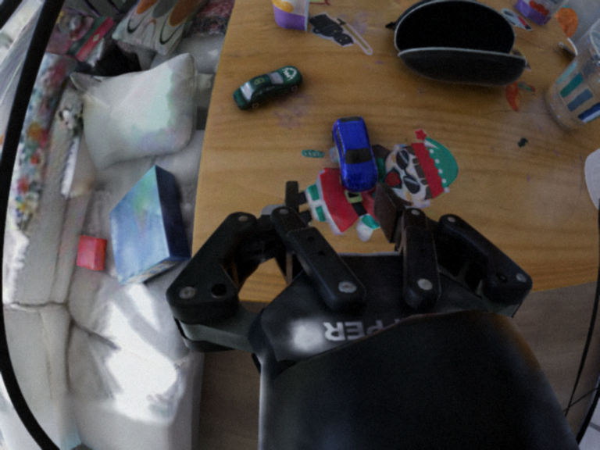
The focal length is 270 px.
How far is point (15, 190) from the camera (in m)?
0.606
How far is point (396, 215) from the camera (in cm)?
13.6
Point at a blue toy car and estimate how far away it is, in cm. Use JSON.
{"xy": [365, 177], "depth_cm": 21.9}
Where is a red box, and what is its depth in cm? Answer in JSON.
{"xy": [88, 245], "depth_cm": 81.8}
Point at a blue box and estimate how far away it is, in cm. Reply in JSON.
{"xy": [161, 228], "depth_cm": 72.9}
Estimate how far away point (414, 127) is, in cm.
24.1
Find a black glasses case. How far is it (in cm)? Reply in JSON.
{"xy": [431, 53], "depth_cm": 20.2}
